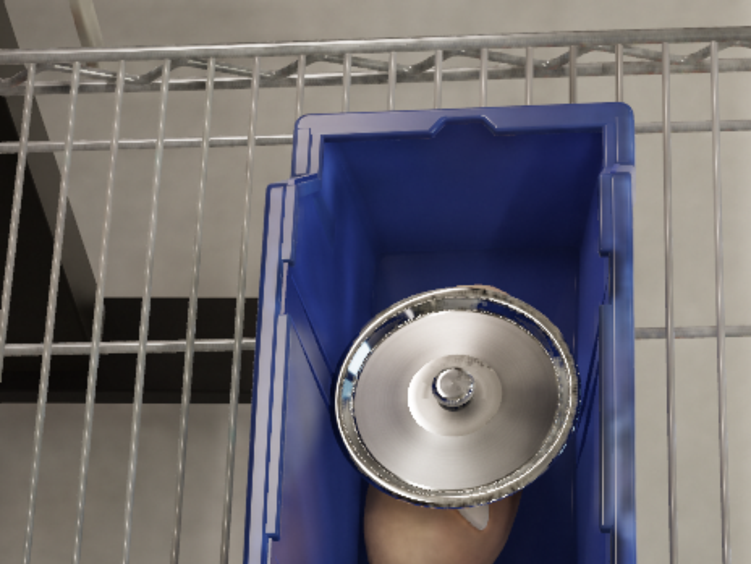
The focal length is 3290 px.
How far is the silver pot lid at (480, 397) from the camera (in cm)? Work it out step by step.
True size ≈ 9.9 cm
Opposite edges: (328, 397), (581, 397)
Size in the image = 581 - 328 = 253 px
Distance = focal length · true size / size in the image = 3290 · 9.9 / 253 = 128.7 cm
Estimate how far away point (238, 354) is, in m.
1.369
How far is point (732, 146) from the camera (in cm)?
227.1
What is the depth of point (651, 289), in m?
2.214
